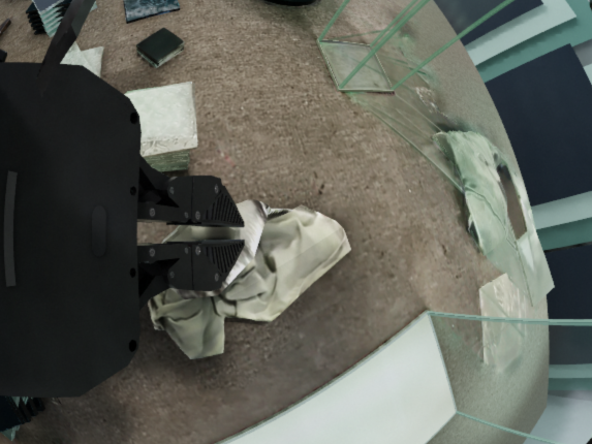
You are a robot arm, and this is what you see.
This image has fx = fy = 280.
Input: Operator question: is the tall clear glass vessel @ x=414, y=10 on the right of the gripper? True or false?
Output: True
Input: gripper pushed 50 millimeters where it points... still short of the tall clear glass vessel? True or false?
Output: False
